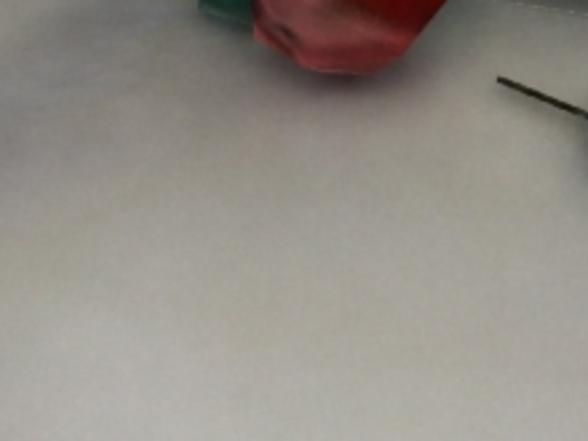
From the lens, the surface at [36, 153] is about 18.8 centimeters away.
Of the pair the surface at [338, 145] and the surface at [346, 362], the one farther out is the surface at [338, 145].
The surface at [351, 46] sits 19.5 centimeters from the camera.
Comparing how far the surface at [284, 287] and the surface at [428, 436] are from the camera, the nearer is the surface at [428, 436].
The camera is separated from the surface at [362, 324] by 14.4 centimeters.
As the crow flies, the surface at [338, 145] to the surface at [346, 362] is 7.2 centimeters.
